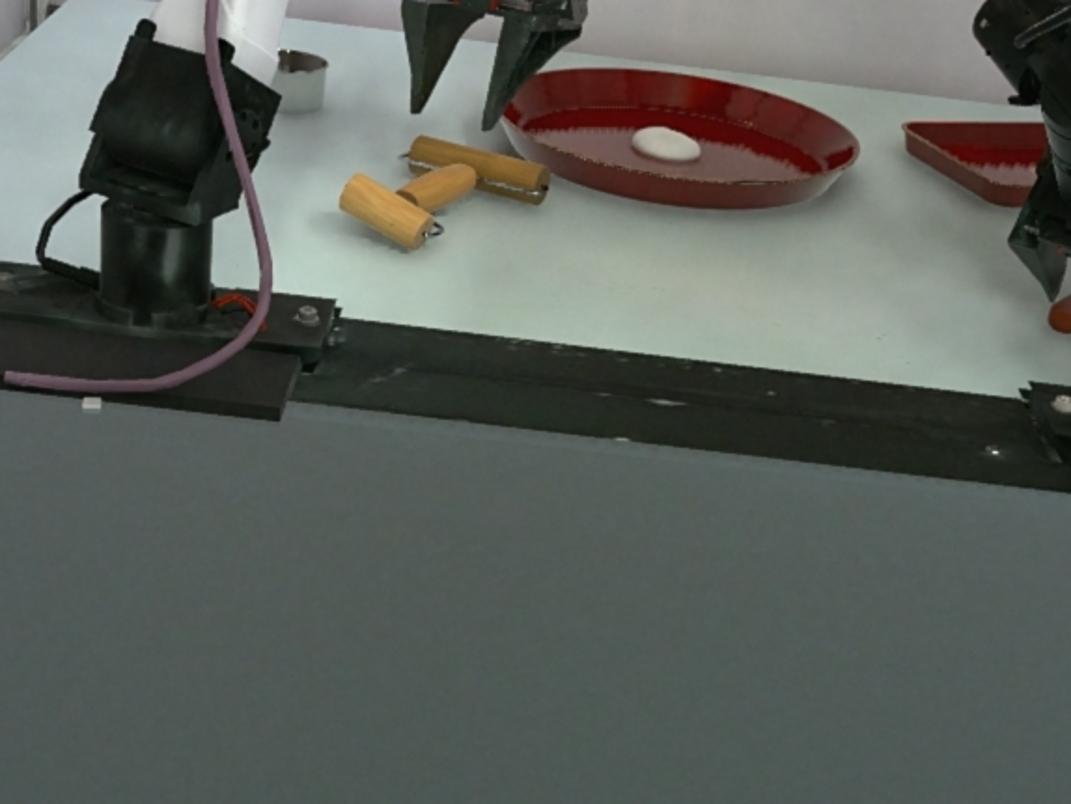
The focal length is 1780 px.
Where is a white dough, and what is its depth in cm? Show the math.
Position in the image: (672, 146)
Endpoints: (632, 136), (699, 152)
Apparent size = √((699 - 632)² + (152 - 136)²) = 69 px
True size ≈ 5.8 cm
Distance from the camera = focal length · true size / apparent size = 1780 · 5.8 / 69 = 149.6 cm
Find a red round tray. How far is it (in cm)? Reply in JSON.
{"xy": [764, 159], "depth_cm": 147.9}
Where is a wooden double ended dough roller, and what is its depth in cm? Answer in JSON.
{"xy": [510, 176], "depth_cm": 130.6}
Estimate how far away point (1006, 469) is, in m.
0.983
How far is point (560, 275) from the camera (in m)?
1.196
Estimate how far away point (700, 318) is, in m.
1.154
